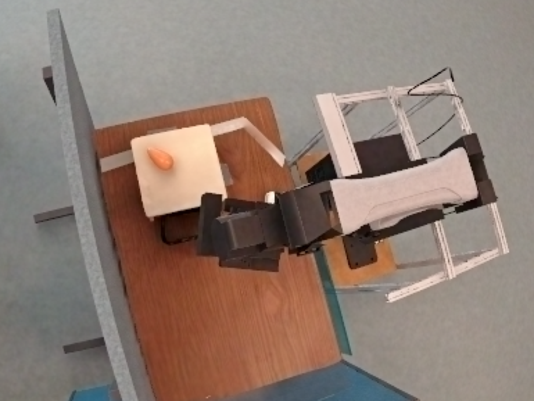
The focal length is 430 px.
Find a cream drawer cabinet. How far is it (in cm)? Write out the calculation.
Position in the image: (176, 183)
Opposite edges: (139, 180), (219, 160)
Size in the image = sqrt((219 - 139)**2 + (180 - 160)**2) = 82 px
Real size ~ 15.1 cm
Depth = focal length * real size / size in the image = 430 * 15.1 / 82 = 79.2 cm
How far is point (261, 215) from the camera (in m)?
0.533
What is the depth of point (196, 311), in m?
0.823
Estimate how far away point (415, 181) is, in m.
0.476
